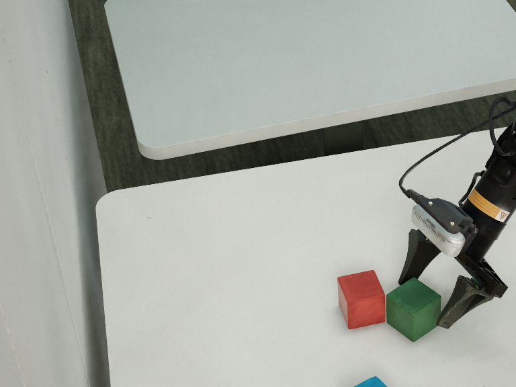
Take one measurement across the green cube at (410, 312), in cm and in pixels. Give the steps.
Real span ≈ 6.9 cm
Endpoints: (397, 330), (429, 287)
Span in the image = √((429 - 397)² + (330 - 287)²) = 54 px
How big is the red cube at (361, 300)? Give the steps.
Real span ≈ 6.8 cm
Endpoints: (356, 273), (367, 325)
Span in the image = √((367 - 356)² + (325 - 273)²) = 53 px
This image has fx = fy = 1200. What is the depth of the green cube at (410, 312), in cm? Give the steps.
Distance = focal length · real span / span in the image = 1200 · 6.9 / 54 = 153.3 cm
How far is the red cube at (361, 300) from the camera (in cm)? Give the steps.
Distance = focal length · real span / span in the image = 1200 · 6.8 / 53 = 154.0 cm
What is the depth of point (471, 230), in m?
1.440
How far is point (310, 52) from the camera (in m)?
2.053
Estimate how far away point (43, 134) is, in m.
1.474
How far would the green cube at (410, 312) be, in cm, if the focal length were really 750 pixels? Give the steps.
Distance = focal length · real span / span in the image = 750 · 6.9 / 54 = 95.8 cm
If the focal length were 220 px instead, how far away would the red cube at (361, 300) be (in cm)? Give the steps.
Distance = focal length · real span / span in the image = 220 · 6.8 / 53 = 28.2 cm
